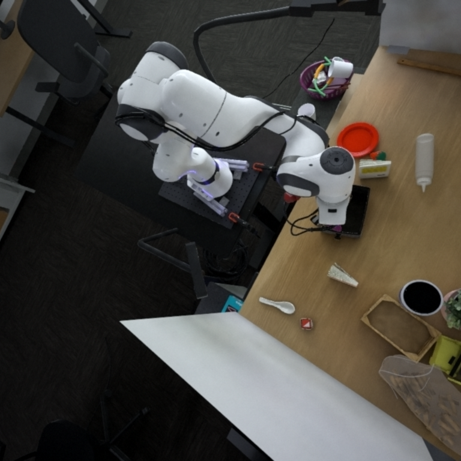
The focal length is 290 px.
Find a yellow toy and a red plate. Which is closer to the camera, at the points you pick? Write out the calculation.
Yellow toy: pixel (451, 358), depth ≈ 76.3 cm
Red plate: pixel (358, 147), depth ≈ 106.0 cm
Comparison: 76.3 < 106.0
Closer to the camera: yellow toy
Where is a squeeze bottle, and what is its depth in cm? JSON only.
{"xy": [423, 171], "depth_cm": 91.6}
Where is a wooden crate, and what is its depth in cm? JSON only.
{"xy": [383, 320], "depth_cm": 91.1}
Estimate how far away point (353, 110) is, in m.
1.100
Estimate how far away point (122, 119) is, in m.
0.607
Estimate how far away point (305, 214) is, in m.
1.092
